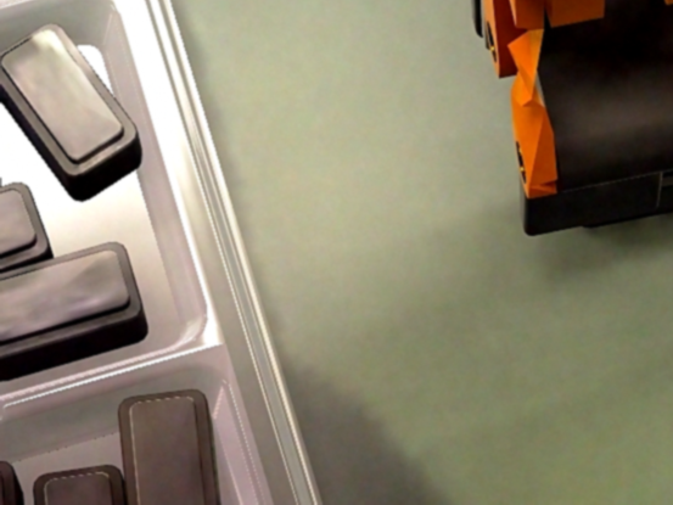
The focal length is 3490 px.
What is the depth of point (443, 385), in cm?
57.9
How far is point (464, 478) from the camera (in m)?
0.572
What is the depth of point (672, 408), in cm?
57.7
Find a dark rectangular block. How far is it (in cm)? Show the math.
Pixel: (48, 68)
Edges: (16, 42), (117, 181)
Span in pixels = sqrt((117 - 16)**2 + (181 - 42)**2) = 172 px
Physical span ~ 2.9 cm
Distance from the camera = focal length * physical span / span in pixels = 3490 * 2.9 / 172 = 58.8 cm
